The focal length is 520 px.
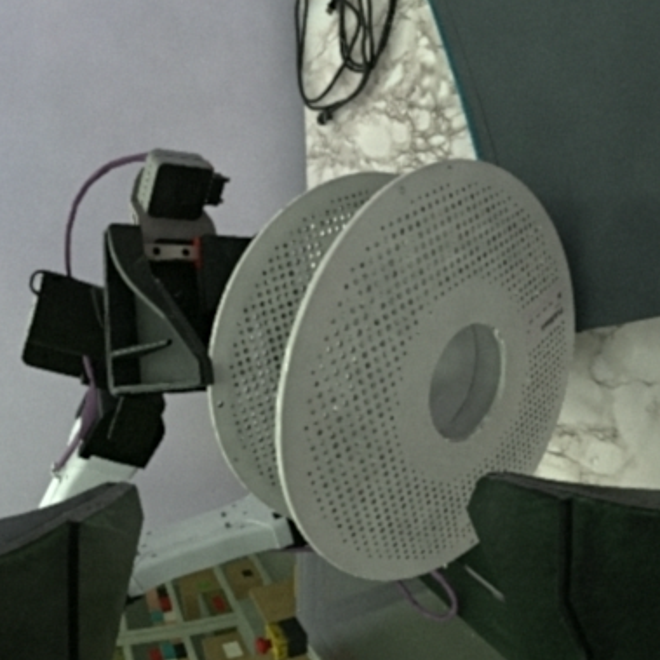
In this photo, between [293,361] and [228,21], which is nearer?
[293,361]

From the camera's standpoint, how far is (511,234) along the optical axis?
9.30 inches

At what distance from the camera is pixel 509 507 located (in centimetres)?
10.9

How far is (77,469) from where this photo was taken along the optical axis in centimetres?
39.2

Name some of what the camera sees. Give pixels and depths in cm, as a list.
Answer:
- long tangled black cable (323,115): 64.6 cm
- empty plastic spool (403,324): 20.2 cm

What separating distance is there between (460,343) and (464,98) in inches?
8.21

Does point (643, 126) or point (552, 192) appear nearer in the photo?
point (643, 126)

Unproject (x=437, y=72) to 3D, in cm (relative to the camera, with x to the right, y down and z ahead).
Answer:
(11.1, -24.4, 45.0)

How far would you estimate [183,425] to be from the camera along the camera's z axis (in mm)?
814

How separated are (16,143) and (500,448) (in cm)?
70.1

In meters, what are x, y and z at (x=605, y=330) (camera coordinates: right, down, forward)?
(0.198, 0.007, 0.338)

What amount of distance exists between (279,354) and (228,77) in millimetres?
623

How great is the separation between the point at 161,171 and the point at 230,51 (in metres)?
0.52

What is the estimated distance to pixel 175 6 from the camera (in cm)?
64.3

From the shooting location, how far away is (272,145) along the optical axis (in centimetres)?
76.9

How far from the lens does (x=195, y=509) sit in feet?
2.83

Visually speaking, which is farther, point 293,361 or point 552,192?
point 552,192

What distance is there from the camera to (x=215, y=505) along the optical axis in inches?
34.53
